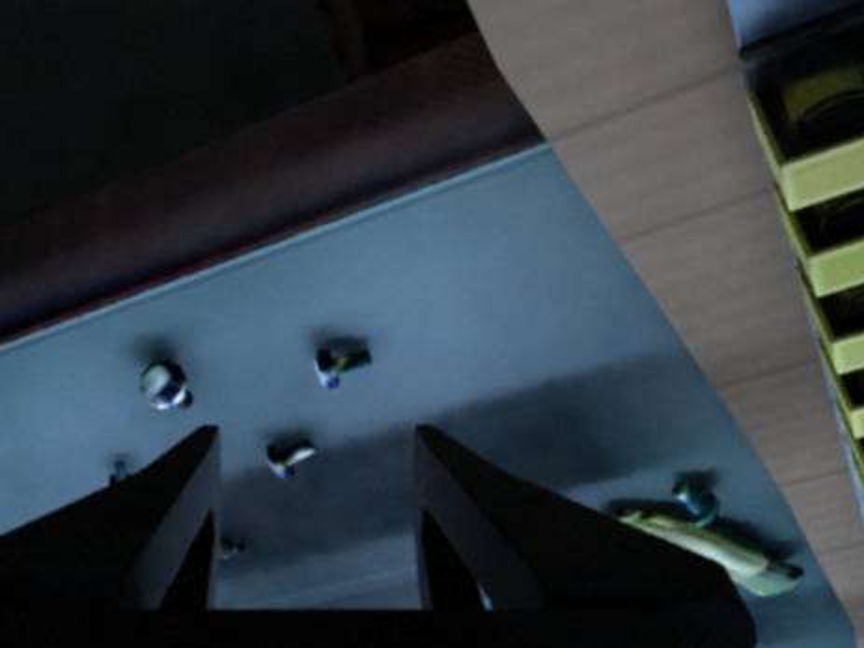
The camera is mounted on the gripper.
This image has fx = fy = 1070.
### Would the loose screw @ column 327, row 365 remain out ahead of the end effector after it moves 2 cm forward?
Yes.

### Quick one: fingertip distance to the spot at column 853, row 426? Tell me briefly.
It measures 10.8 cm.

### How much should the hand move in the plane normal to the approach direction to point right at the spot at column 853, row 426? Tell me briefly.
Go 10.4 cm to the right and 1.1 cm down.

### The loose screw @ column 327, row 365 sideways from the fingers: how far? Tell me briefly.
Best guess: 0.3 cm to the right.

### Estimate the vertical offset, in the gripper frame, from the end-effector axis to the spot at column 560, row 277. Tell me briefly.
It's 1.1 cm up.

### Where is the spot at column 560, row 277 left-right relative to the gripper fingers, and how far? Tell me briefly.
Approximately 4.9 cm to the right.

